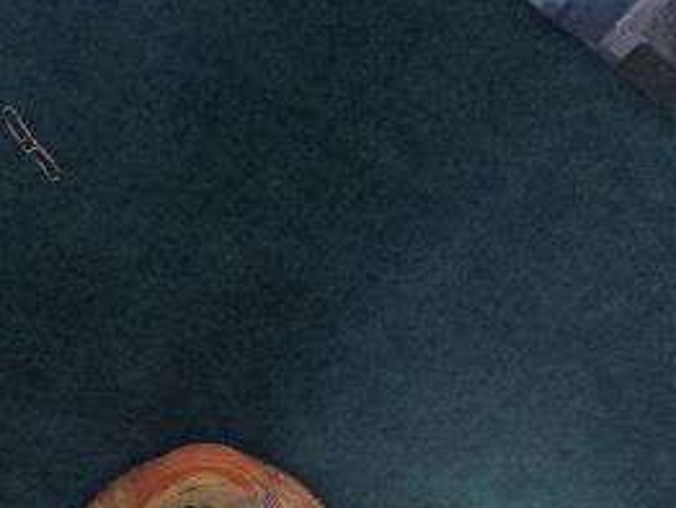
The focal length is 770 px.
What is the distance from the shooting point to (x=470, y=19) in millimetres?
443

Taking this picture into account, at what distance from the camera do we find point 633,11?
2.038 feet

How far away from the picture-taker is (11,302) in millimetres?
387

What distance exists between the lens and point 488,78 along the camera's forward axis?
0.442 m

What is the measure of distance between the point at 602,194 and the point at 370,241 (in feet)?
0.418

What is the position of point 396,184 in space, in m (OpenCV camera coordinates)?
(0.029, -0.038, 0.427)

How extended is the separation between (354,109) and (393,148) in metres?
0.030

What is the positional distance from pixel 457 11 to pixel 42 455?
328 millimetres

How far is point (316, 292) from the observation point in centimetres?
41.4

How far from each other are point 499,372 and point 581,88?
16.1cm

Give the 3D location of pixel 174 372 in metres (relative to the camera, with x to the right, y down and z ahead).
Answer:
(-0.087, 0.062, 0.398)

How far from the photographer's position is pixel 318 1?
43.0cm

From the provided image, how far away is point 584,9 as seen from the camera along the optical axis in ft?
2.689

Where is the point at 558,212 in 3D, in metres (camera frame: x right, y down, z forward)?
(0.114, -0.022, 0.440)

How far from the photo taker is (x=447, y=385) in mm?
421

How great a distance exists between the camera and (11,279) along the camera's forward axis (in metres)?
0.388
